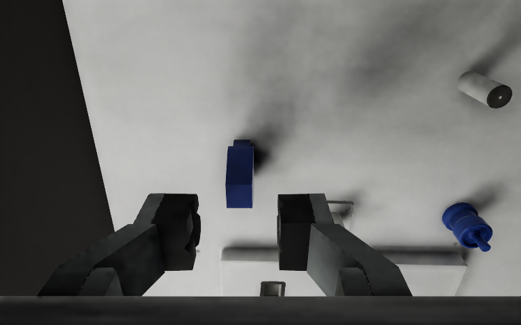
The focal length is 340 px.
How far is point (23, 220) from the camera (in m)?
0.163
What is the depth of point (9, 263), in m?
0.176
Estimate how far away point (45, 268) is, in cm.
17.8
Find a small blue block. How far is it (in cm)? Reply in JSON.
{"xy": [240, 164], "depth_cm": 12.0}
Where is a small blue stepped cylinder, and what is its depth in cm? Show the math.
Pixel: (461, 219)
Edge pixels: (450, 206), (488, 250)
Span in the image = sqrt((488 - 450)^2 + (250 - 206)^2) = 58 px
Physical span ≈ 2.3 cm
Distance = focal length * physical span / span in the image = 340 * 2.3 / 58 = 13.5 cm
